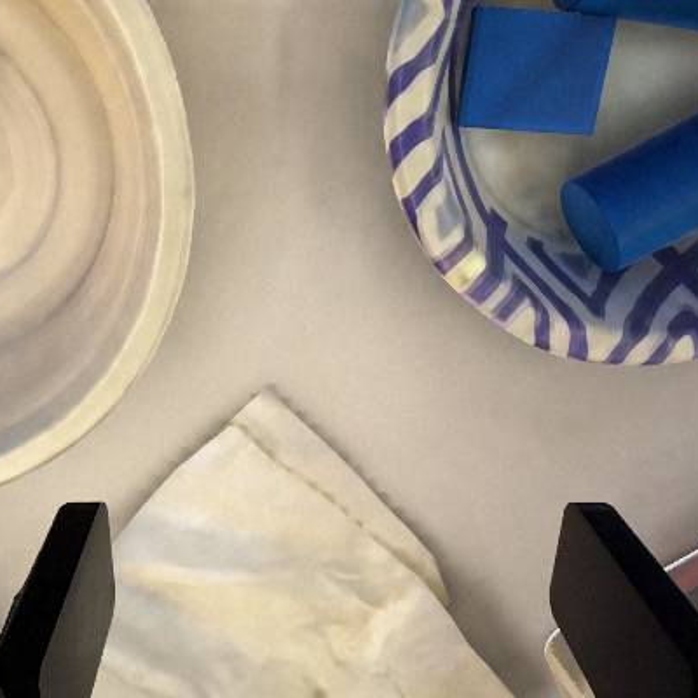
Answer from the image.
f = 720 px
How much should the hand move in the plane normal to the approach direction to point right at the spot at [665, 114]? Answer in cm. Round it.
right by 11 cm / up by 6 cm
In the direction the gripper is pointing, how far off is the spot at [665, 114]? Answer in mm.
about 117 mm
